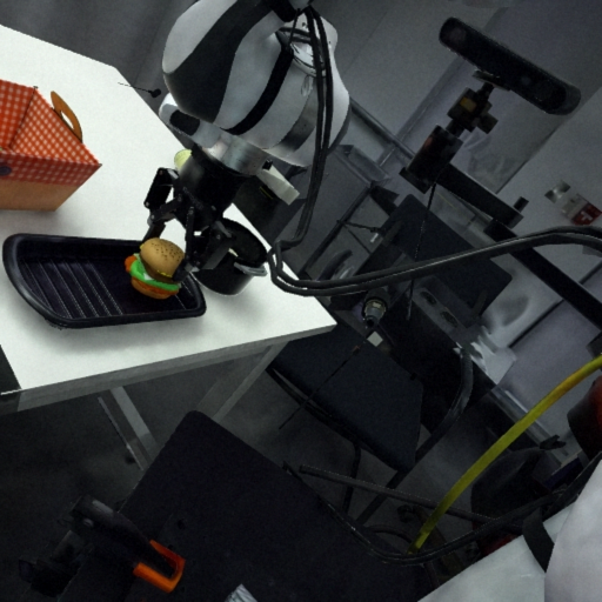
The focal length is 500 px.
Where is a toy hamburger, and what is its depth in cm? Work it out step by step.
Location: (151, 274)
Edges: (150, 296), (157, 237)
Size in pixels = sqrt((157 - 150)**2 + (296 - 237)**2) = 59 px
Actual size ~ 7.7 cm
Distance = focal length * actual size / size in pixels = 500 * 7.7 / 59 = 65.3 cm
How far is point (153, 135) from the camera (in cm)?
112.1
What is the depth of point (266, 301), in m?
0.877
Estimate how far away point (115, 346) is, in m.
0.587
